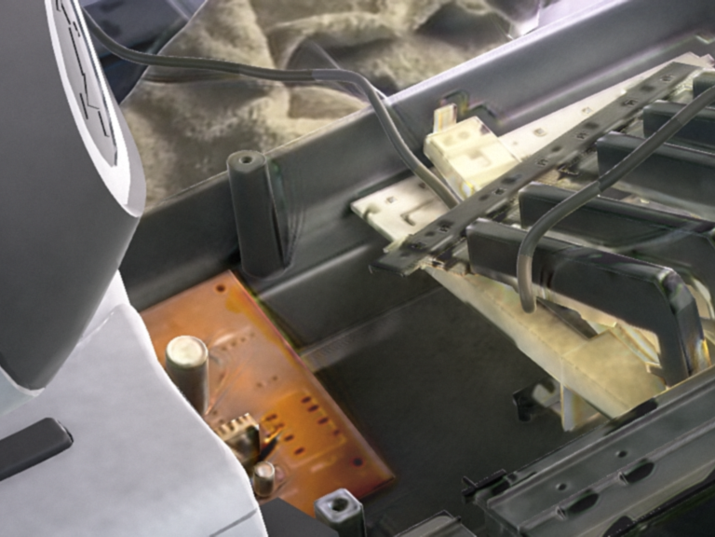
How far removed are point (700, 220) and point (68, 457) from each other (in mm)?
438

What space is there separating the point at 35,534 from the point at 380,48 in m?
0.676

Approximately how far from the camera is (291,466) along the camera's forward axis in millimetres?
874

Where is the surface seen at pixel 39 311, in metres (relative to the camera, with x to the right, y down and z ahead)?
(-0.045, 0.006, 0.365)

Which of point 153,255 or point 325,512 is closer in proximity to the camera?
point 325,512

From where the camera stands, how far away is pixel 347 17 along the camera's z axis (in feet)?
3.563

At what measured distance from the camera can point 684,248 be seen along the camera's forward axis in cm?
84.2

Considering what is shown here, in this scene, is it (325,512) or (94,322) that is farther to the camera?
(325,512)

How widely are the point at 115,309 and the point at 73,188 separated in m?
0.111

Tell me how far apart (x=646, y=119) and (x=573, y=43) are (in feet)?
0.258

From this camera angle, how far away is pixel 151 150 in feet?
3.427

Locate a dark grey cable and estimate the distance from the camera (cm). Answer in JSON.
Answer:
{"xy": [704, 101], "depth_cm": 85.0}

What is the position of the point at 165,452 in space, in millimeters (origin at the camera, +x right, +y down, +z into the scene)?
(-32, 31, 435)

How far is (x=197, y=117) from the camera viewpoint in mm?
1045

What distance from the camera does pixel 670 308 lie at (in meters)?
0.821

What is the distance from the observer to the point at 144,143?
1049 mm

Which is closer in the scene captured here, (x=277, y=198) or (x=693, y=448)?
(x=693, y=448)

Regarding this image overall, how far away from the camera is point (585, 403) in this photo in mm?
881
